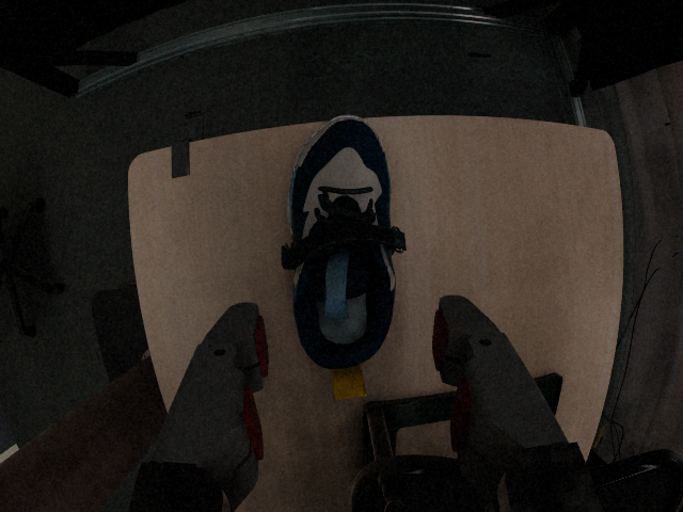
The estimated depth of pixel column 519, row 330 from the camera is 30.5 centimeters.
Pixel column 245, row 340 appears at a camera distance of 14.6 centimeters.
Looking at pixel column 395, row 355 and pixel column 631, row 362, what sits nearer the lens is pixel column 395, row 355.
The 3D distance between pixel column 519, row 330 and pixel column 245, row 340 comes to 29.4 centimeters.
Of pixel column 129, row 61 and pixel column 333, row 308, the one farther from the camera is pixel column 129, row 61.
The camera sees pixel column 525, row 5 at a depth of 70.2 centimeters.
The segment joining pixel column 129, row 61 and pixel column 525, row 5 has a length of 138.1 centimeters.
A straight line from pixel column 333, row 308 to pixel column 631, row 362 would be 163.3 centimeters long.
